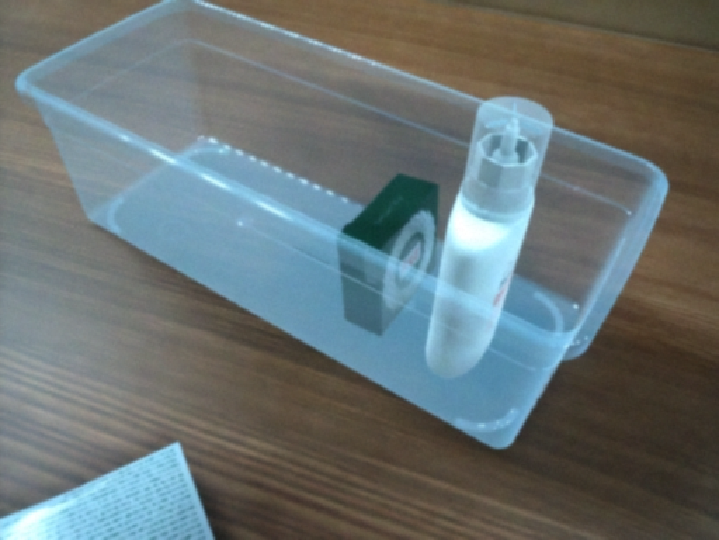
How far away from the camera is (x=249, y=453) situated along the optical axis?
0.296 metres

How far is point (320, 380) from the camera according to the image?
325mm

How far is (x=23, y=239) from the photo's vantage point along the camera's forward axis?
0.388m

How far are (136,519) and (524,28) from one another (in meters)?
0.551

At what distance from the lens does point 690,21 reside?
583 mm

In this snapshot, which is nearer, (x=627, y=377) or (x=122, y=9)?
(x=627, y=377)

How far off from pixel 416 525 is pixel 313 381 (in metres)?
0.087

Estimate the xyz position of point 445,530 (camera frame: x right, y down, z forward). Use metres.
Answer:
(0.037, 0.113, 0.274)

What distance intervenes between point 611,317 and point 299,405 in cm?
18.4

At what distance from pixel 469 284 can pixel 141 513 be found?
0.161m

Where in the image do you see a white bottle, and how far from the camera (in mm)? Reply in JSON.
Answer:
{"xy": [482, 243], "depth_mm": 258}

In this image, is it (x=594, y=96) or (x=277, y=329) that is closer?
(x=277, y=329)

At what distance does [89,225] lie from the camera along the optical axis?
1.309ft

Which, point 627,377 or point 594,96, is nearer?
point 627,377

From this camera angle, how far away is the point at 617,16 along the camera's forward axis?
599mm

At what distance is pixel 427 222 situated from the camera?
0.344 meters

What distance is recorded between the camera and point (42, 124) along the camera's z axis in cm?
47.3

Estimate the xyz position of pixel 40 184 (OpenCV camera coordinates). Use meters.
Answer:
(-0.214, -0.057, 0.425)
